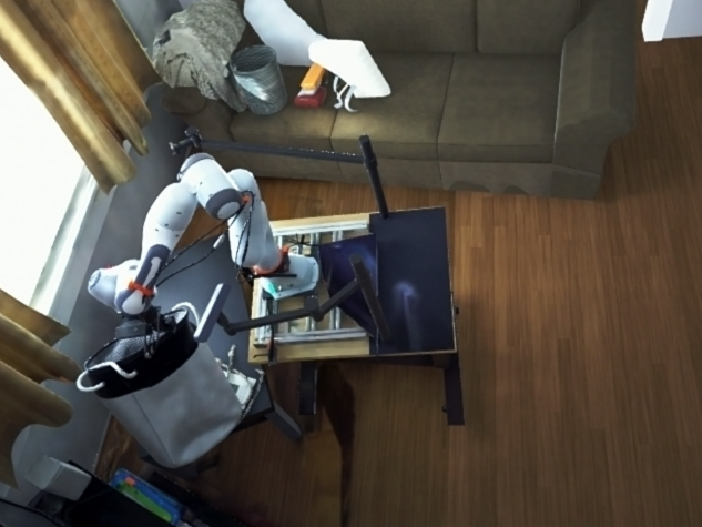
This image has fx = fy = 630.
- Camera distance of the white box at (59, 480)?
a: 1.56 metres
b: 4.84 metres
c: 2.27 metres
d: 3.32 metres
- c: 2.27 metres
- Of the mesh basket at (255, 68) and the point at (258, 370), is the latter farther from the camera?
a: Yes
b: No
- b: No
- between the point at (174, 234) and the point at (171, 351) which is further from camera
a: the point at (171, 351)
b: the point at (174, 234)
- a: the point at (171, 351)
